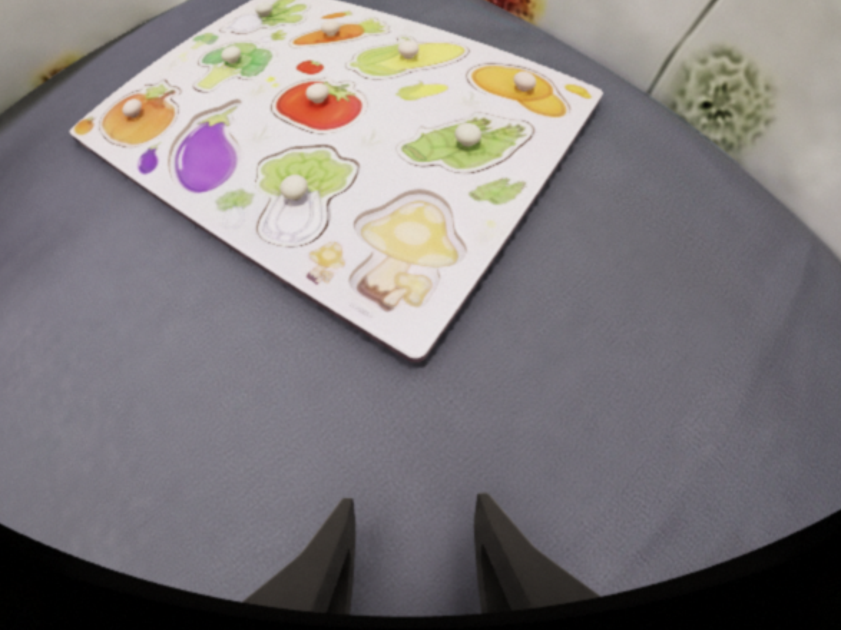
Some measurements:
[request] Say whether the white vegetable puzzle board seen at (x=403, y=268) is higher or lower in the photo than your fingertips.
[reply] higher
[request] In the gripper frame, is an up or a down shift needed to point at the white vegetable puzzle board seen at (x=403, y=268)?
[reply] up
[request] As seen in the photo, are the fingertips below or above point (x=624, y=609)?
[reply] above
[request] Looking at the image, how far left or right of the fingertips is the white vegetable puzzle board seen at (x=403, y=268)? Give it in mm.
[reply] left: 4
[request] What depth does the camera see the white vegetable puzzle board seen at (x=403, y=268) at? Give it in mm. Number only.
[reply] 210
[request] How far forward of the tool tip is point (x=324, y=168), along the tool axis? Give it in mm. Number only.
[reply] 151
